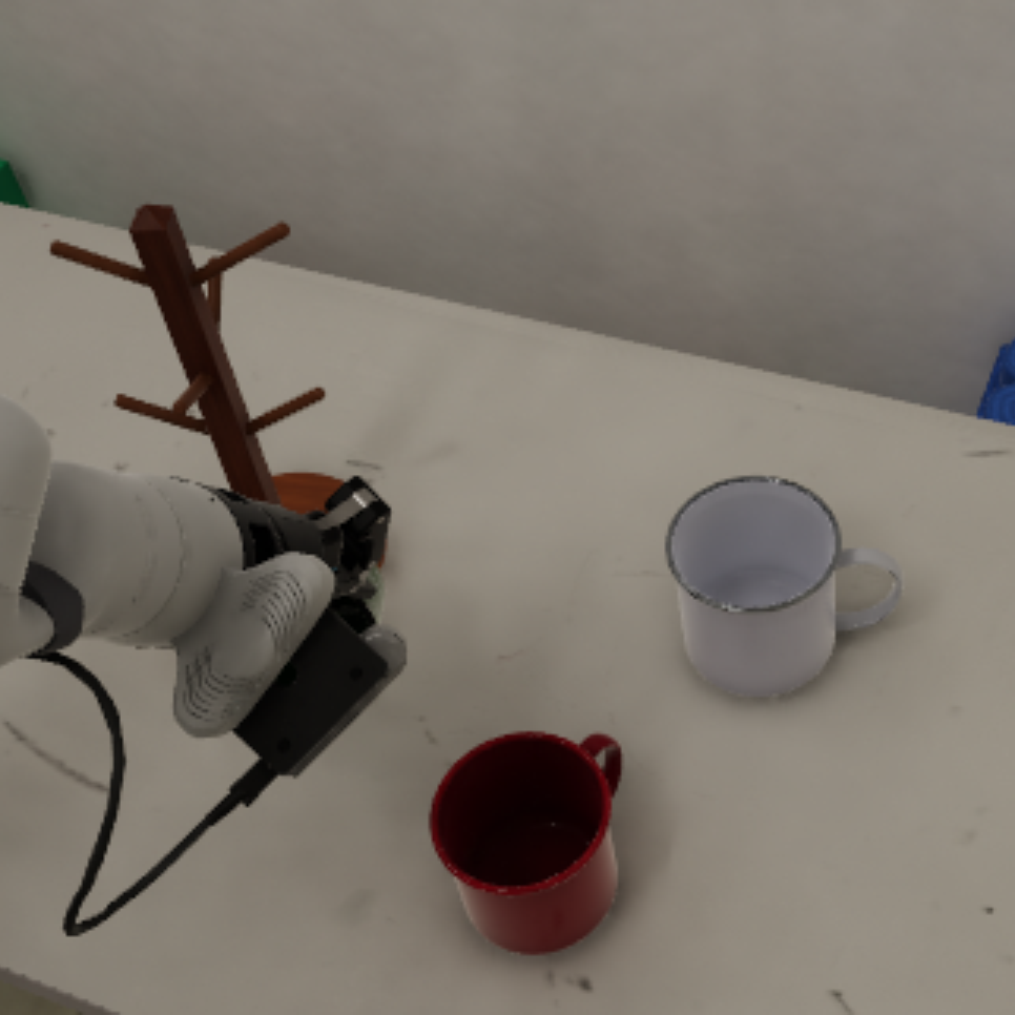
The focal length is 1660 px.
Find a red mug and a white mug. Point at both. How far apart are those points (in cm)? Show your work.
Red mug: pixel (546, 871), depth ≈ 98.1 cm
White mug: pixel (748, 562), depth ≈ 110.8 cm
Offset across the image ≈ 21.2 cm
Depth offset = 110.8 − 98.1 = 12.7 cm
Distance = √(offset across the image² + depth offset²) = √(21.2² + 12.7²) = 24.7 cm
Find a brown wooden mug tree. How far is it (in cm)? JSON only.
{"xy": [184, 323], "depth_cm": 97.4}
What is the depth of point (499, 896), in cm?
89.6
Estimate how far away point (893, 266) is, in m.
1.367
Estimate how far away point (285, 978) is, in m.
0.952
